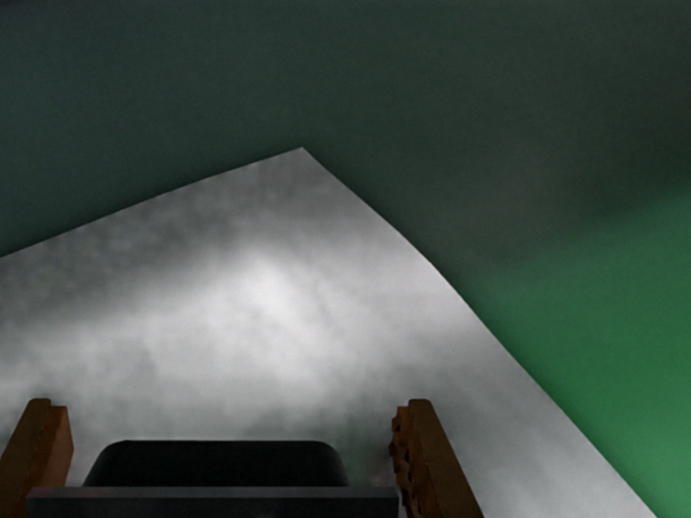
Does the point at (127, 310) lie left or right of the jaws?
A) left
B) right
A
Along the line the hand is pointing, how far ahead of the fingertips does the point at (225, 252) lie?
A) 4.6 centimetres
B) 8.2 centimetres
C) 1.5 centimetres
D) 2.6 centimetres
A
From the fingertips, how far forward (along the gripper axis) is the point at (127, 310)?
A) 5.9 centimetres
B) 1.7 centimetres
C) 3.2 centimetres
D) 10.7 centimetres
C
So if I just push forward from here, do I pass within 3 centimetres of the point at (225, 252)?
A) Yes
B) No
A
